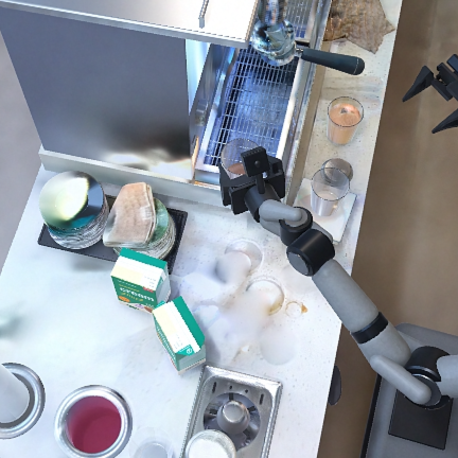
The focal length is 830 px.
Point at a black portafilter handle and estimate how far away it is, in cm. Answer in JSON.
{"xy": [347, 64], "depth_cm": 159.1}
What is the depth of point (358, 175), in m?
1.811
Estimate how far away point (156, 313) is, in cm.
153.6
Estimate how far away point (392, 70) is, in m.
2.944
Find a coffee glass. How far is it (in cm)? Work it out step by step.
Position in the image: (338, 111)
Edge pixels: (345, 96), (345, 145)
Size in the image = 145 − 96 = 49 px
Actual size ≈ 10.8 cm
Distance from the camera = focal length × actual size ÷ size in the image = 830 × 10.8 ÷ 49 = 182.9 cm
